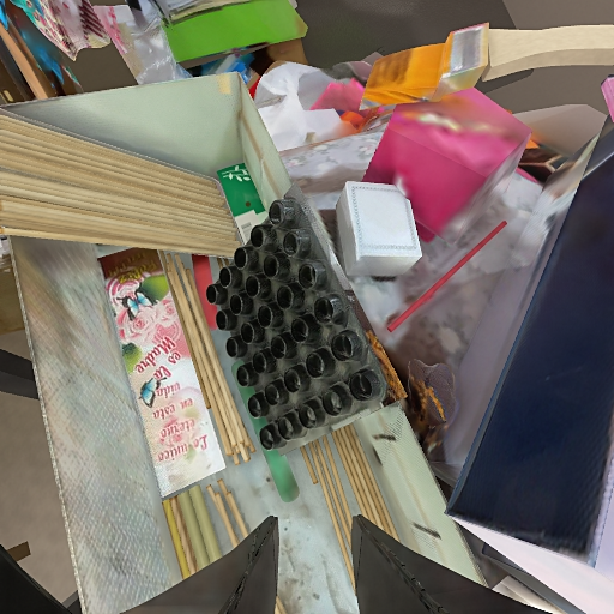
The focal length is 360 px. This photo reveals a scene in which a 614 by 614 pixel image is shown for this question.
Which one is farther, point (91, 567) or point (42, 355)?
point (42, 355)

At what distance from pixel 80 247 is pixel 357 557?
0.882 feet

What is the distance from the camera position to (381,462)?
8.80 inches

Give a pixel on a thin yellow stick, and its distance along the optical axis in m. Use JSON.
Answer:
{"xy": [179, 546], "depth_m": 0.215}

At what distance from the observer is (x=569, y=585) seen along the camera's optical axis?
0.119m

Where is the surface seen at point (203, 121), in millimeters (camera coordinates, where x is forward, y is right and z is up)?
(261, -76, 135)

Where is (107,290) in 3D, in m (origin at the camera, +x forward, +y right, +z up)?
(0.272, -0.152, 0.012)

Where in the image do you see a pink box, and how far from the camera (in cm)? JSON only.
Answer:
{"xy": [444, 142], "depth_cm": 22.0}

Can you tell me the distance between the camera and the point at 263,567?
0.075 m

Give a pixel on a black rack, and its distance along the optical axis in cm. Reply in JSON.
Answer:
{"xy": [309, 341], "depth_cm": 20.2}

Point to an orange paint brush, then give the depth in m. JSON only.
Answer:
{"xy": [422, 74], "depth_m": 0.206}

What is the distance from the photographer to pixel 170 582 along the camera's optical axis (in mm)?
199

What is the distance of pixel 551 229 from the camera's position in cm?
23.9

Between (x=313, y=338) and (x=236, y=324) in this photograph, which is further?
(x=236, y=324)

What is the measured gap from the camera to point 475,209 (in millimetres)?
247

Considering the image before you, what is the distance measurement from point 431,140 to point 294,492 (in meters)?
0.238

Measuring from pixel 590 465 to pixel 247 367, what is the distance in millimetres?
185

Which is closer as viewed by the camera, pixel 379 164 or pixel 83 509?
pixel 83 509

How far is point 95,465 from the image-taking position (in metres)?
0.174

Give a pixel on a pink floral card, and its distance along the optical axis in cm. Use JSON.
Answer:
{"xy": [170, 383], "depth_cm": 25.2}

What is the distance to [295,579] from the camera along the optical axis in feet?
0.716

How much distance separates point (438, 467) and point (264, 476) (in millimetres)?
111
